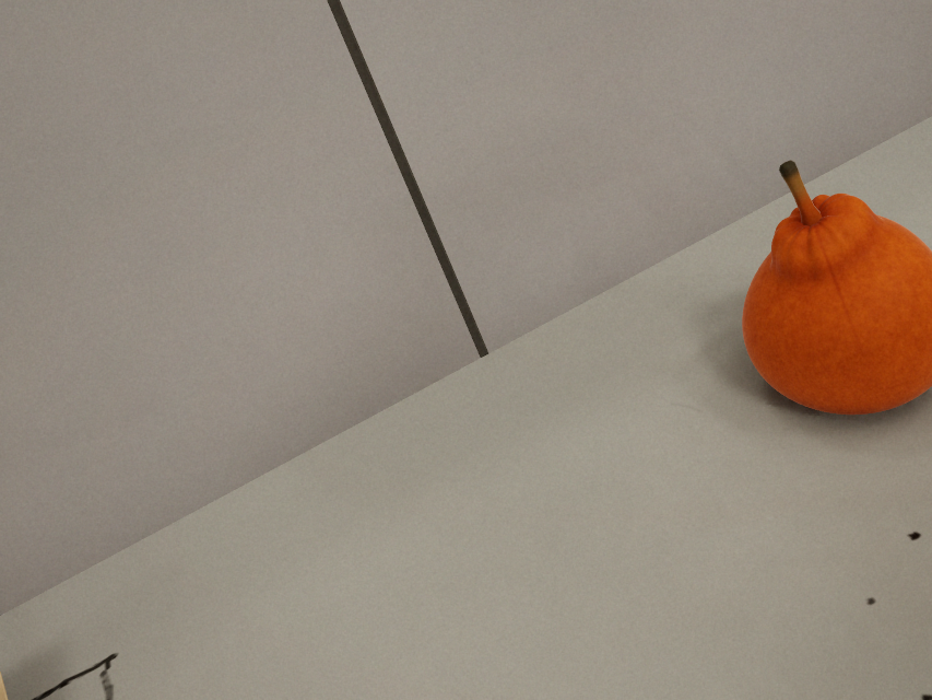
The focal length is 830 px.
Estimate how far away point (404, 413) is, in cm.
41.8
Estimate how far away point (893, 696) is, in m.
0.238
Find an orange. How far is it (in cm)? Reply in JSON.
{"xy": [826, 294], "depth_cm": 29.6}
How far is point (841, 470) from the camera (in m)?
0.310
